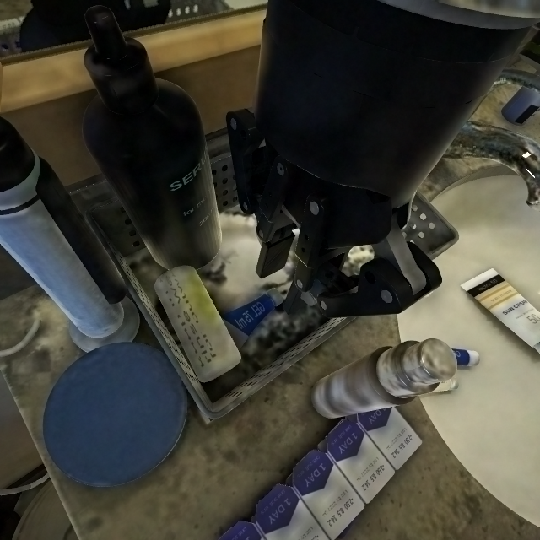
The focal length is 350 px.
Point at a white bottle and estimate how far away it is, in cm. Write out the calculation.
Pixel: (211, 353)
Opposite edges: (170, 269), (222, 373)
Size in pixels = sqrt((222 - 170)**2 + (373 - 269)**2) = 116 px
True size ~ 7.8 cm
Depth = focal length * true size / size in pixels = 350 * 7.8 / 116 = 23.5 cm
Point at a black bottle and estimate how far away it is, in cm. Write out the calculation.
Pixel: (173, 209)
Opposite edges: (113, 191), (210, 164)
Size in pixels = sqrt((210 - 113)**2 + (191 - 164)**2) = 101 px
True size ~ 5.4 cm
Depth = focal length * true size / size in pixels = 350 * 5.4 / 101 = 18.7 cm
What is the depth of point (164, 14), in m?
0.17
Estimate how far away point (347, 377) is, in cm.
19.1
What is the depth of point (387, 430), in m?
0.24
